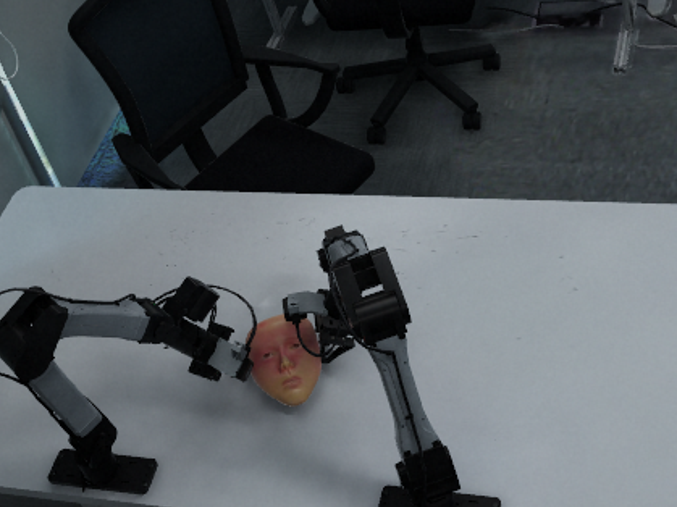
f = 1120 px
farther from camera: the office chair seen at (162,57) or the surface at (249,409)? office chair seen at (162,57)
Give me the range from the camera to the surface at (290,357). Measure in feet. 6.8
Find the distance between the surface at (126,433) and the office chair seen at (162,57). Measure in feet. 3.8
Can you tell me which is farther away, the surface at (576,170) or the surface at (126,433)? surface at (576,170)
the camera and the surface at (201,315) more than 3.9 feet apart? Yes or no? yes
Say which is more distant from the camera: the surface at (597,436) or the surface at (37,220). surface at (37,220)
